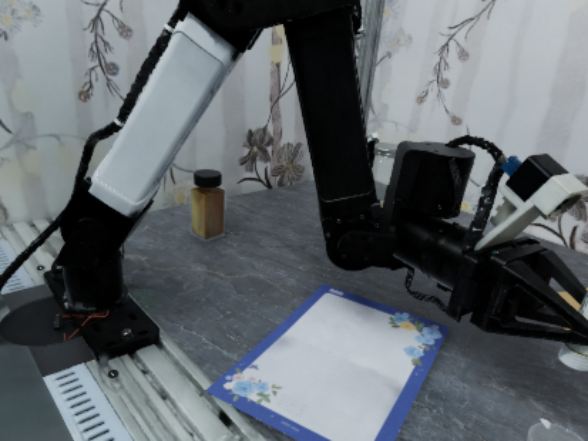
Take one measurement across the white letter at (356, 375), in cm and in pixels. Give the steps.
Physical size: about 16.7 cm
Endpoints: (270, 333), (411, 403)
Size in pixels = sqrt((411 - 270)^2 + (403 - 333)^2) = 157 px
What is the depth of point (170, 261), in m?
0.678
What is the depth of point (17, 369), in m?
0.441
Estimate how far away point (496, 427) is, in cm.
42.3
